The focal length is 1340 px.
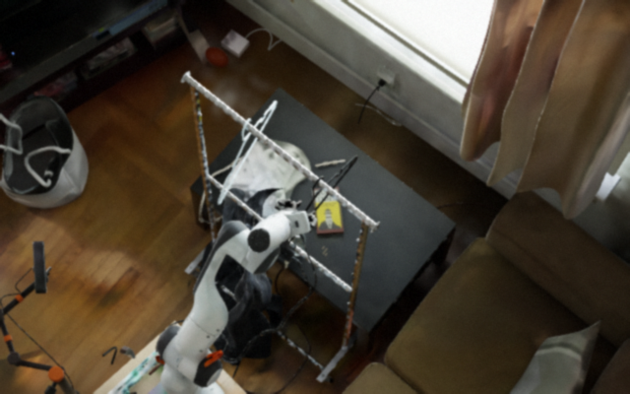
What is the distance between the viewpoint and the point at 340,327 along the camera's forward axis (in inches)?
220.08

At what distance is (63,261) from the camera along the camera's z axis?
18.605 ft

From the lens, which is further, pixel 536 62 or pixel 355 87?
pixel 355 87

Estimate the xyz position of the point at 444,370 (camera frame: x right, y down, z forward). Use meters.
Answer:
(0.489, 0.656, 5.058)

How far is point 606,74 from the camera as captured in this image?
160.84 inches

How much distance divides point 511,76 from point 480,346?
1.131m

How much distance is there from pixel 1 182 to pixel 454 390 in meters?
1.992

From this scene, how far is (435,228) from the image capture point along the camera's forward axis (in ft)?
17.284

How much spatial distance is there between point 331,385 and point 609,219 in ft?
4.311

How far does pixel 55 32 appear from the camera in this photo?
5.425 meters

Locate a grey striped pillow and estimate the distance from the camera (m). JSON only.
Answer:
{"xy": [573, 357], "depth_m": 4.888}

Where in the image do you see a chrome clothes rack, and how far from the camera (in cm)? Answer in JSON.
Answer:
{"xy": [346, 347], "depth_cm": 542.1}

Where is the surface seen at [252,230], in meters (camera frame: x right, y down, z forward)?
(-0.179, 0.098, 3.846)

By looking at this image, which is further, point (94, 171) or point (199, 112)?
point (94, 171)

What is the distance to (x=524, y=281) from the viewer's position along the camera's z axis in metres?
5.208

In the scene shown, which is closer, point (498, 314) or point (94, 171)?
point (498, 314)

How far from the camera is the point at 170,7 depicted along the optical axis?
576.7 cm

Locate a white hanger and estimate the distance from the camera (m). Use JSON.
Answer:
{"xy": [221, 194], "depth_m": 4.221}

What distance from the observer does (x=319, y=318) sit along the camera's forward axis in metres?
5.602

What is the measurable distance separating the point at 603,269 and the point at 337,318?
1200 mm
